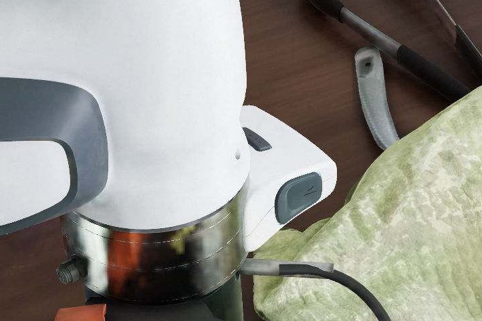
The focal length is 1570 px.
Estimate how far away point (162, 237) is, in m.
0.68
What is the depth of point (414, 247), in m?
1.03
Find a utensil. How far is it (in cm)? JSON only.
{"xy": [368, 75], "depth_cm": 127.0}
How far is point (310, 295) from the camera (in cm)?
99.5
